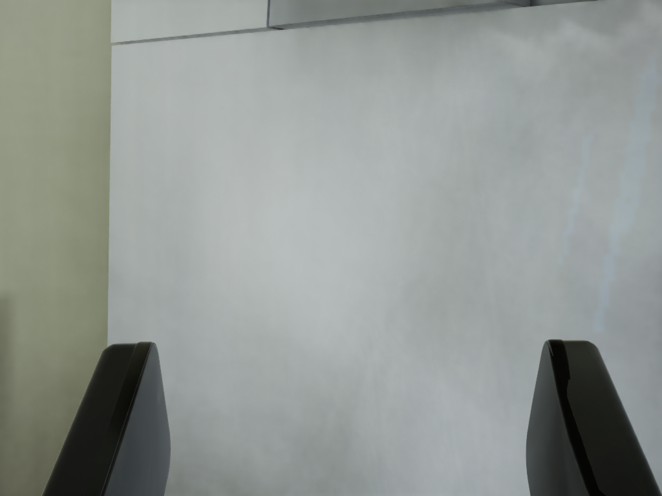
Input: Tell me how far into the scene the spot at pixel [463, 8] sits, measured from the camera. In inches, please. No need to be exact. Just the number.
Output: 14
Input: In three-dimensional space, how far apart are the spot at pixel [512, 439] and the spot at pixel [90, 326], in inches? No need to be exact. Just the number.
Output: 27
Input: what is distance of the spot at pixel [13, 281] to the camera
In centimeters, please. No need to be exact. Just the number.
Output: 85
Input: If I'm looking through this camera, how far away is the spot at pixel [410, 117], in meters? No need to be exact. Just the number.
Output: 0.39
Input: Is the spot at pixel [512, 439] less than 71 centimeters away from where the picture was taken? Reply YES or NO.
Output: YES
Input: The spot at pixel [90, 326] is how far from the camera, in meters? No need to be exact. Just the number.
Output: 0.92
